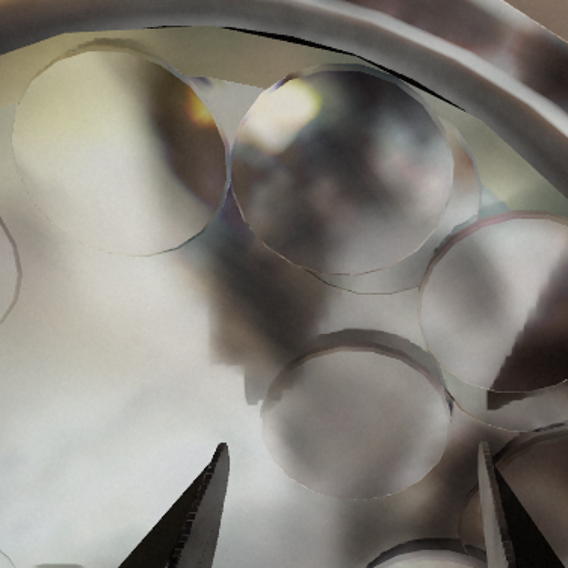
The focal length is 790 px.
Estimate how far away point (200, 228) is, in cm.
9.2
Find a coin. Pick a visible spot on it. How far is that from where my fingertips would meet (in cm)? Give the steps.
Where the fingertips would meet: pixel (353, 458), depth ~ 9.6 cm
Coin: pixel (351, 410), depth ~ 10.1 cm
Forward = object depth - fingertip depth = 10.1 - 9.6 = 0.5 cm
Right of the fingertips ~ 0.0 cm
Down from the fingertips ~ -0.5 cm
Distance = sqrt(forward**2 + right**2 + down**2) = sqrt(0.5**2 + 0.0**2 + (-0.5)**2) = 0.7 cm
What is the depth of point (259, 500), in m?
0.111
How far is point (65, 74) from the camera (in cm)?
8.5
